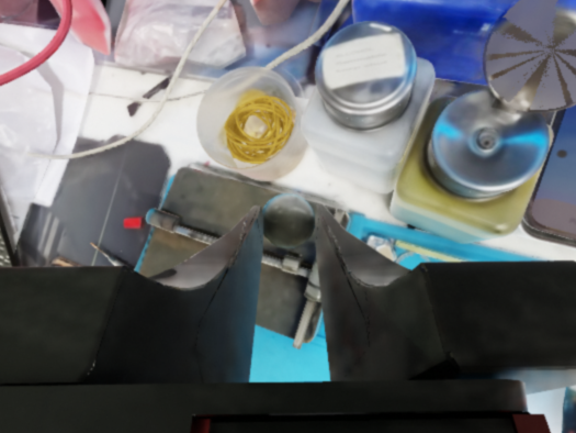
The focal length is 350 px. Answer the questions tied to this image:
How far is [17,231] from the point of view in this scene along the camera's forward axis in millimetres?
322

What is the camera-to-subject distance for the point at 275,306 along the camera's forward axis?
23.9 cm

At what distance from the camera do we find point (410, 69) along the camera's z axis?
14.3cm

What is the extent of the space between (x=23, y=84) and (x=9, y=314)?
345 mm

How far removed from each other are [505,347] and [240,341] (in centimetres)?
8.5

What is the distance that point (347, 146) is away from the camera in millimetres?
171

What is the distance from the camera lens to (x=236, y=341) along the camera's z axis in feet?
0.321

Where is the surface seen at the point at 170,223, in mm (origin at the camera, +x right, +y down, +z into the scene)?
(-85, 5, 255)

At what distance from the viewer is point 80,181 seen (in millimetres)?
316

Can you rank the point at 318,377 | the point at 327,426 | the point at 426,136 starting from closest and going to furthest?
the point at 327,426, the point at 426,136, the point at 318,377

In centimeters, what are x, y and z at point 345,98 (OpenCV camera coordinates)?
(2.5, -5.1, 14.8)

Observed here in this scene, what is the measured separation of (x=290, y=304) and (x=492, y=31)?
0.185m

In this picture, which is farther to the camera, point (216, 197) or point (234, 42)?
point (234, 42)

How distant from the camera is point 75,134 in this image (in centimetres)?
32.2

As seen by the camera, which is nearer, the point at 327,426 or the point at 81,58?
the point at 327,426

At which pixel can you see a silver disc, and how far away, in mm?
[544,32], 114 mm

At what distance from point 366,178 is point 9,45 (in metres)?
0.369

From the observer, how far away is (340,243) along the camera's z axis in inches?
3.90
